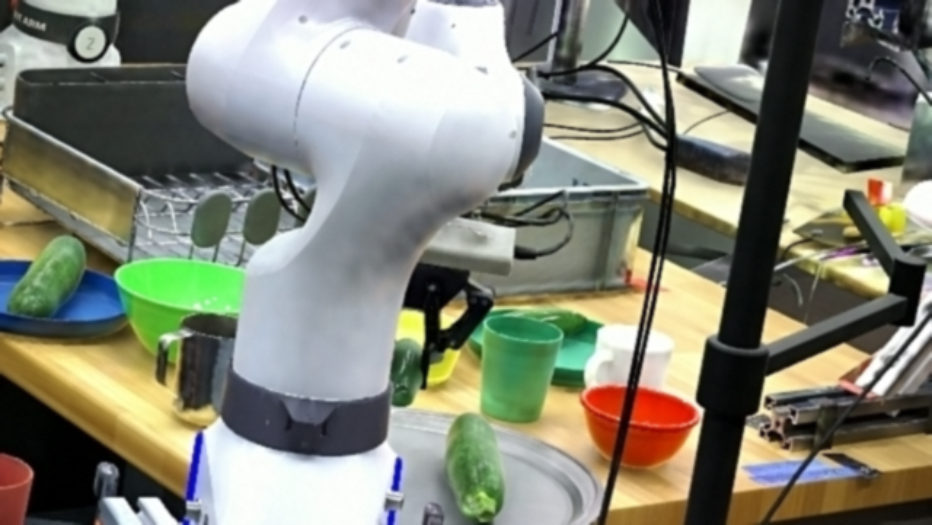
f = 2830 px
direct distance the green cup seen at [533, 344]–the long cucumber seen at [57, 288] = 46 cm
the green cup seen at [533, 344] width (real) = 7 cm
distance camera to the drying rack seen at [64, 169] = 285 cm
